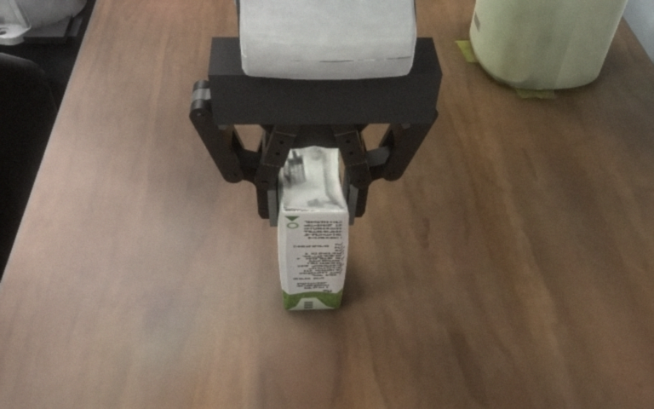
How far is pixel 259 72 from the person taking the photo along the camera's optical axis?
23.7cm

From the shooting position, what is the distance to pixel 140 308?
458mm

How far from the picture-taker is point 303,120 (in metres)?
0.265

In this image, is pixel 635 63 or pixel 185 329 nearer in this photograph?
pixel 185 329

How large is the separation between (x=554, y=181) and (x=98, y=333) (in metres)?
0.383

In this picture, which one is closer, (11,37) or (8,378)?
(8,378)

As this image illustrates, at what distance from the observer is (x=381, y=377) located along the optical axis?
1.406 ft

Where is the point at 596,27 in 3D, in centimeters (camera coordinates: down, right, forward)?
(-16.1, 24.6, 59.3)

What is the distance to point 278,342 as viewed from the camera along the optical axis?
44.3cm

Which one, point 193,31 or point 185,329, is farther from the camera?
point 193,31

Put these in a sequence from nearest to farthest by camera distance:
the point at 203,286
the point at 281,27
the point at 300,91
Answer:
the point at 281,27
the point at 300,91
the point at 203,286

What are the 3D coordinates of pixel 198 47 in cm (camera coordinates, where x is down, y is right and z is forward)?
(-16.1, -13.1, 66.6)

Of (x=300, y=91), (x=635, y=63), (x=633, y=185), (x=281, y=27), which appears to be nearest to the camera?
(x=281, y=27)

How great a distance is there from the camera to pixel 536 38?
598 mm

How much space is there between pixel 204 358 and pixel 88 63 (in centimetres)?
35.5

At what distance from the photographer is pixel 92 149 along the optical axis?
562mm

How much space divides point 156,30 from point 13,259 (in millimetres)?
306

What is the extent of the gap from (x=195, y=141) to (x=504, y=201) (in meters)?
0.271

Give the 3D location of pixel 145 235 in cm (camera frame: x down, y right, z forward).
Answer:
(2.4, -14.0, 50.1)

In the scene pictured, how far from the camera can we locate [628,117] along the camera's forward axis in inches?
24.24

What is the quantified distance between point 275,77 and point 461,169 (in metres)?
0.350

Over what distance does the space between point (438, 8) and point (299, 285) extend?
1.402 feet

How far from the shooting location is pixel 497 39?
2.032ft
